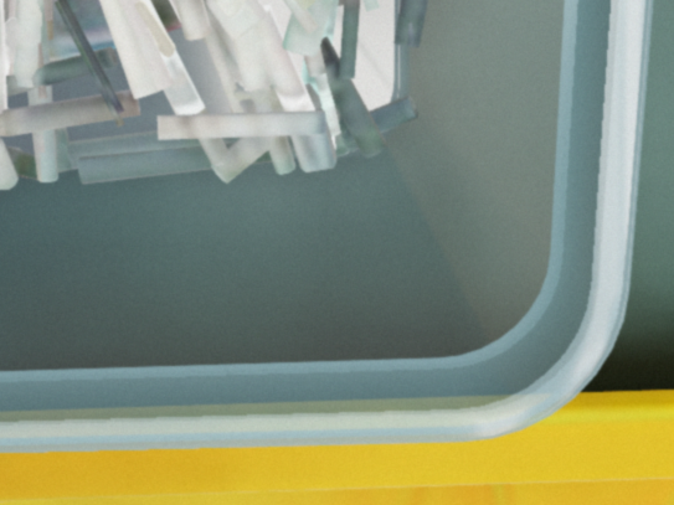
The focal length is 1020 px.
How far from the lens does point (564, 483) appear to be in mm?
182

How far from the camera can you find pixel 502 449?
5.59 inches

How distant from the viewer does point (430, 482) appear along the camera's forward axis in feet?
0.47

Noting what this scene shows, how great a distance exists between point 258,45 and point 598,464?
75 mm

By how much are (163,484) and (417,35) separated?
7.2 centimetres

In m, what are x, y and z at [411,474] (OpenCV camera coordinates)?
(0.010, 0.031, 0.143)

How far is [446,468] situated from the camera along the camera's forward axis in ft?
0.47

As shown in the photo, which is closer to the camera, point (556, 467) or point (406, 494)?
point (556, 467)

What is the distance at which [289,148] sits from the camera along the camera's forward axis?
0.498 ft

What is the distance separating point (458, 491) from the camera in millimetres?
181

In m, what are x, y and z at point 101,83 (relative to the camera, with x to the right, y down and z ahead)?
(-0.033, -0.023, 0.141)

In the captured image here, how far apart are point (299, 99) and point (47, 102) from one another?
1.42 inches

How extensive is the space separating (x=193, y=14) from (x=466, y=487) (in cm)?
9.5

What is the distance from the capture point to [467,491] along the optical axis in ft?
0.59

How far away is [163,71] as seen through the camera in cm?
13.7

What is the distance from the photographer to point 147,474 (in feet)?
0.46

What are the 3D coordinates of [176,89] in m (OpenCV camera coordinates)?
(-0.022, -0.022, 0.141)

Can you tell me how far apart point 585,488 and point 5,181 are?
0.11 m

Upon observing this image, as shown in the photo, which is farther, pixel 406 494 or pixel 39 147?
pixel 406 494

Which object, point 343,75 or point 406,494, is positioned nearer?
point 343,75
